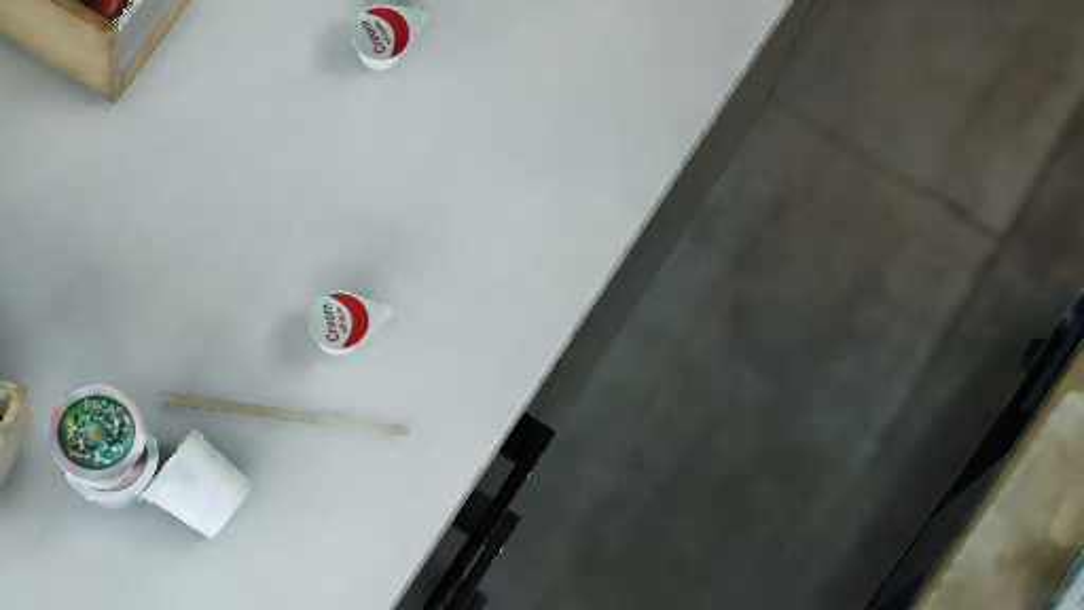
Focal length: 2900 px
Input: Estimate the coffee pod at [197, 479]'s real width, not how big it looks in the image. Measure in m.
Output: 0.04
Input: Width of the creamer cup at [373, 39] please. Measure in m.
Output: 0.03
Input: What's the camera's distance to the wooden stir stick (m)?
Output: 1.60
